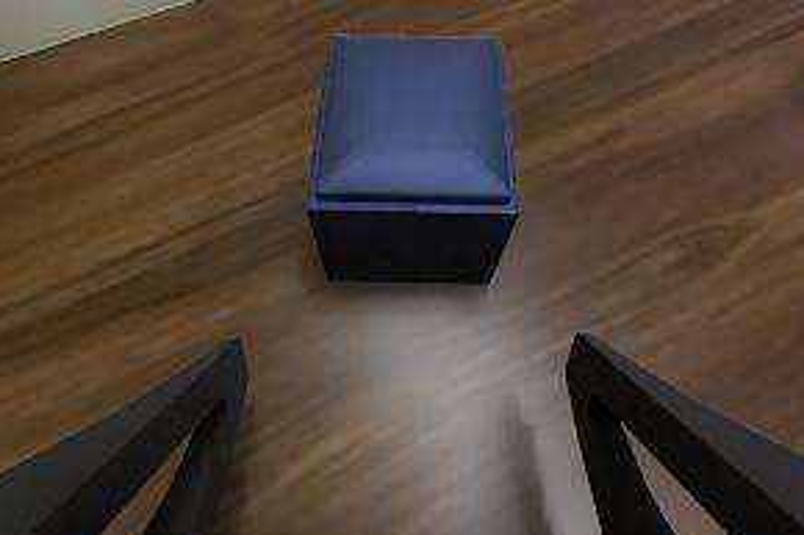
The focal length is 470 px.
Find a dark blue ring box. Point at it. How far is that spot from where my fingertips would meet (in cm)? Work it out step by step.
Where the fingertips would meet: pixel (405, 354), depth ≈ 11.6 cm
Dark blue ring box: pixel (420, 117), depth ≈ 12.9 cm
Forward = object depth − fingertip depth = 12.9 − 11.6 = 1.3 cm
Right of the fingertips ≈ 0.4 cm
Down from the fingertips ≈ -6.3 cm
Straight-line distance = √(forward² + right² + down²) = √(1.3² + 0.4² + (-6.3)²) = 6.4 cm
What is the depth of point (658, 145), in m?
0.194
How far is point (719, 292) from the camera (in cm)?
16.4
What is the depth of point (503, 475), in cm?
13.9
